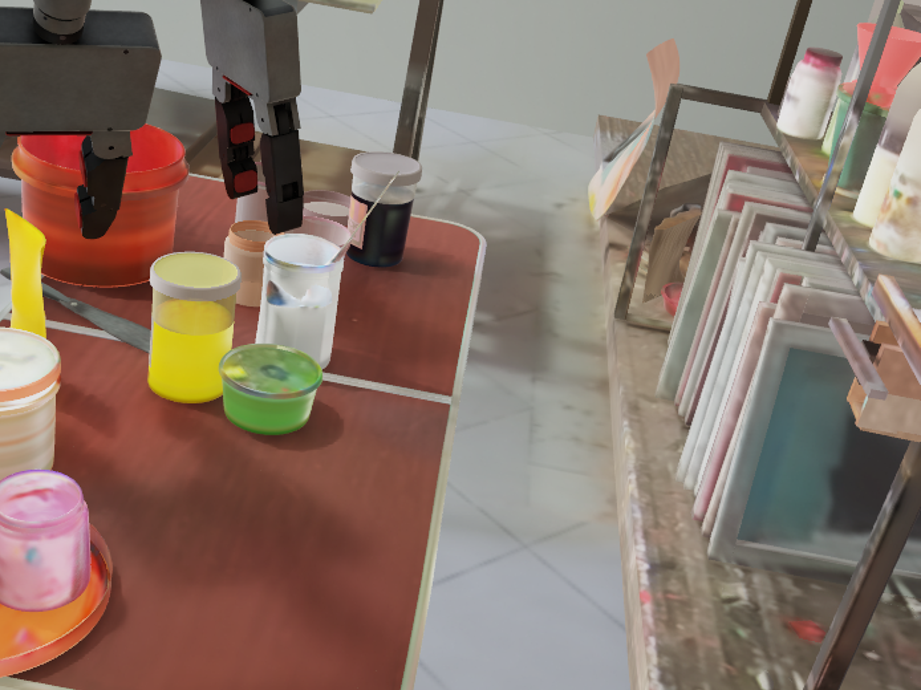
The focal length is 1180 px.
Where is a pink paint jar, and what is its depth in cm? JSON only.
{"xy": [25, 523], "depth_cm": 100.2}
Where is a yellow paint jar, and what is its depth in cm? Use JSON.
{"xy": [175, 361], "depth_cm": 135.8}
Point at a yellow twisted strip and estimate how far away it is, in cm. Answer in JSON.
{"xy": [29, 274], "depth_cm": 130.0}
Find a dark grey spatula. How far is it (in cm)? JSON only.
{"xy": [122, 327], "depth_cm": 151.8}
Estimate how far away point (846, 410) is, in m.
2.175
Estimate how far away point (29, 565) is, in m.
1.018
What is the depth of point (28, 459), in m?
1.179
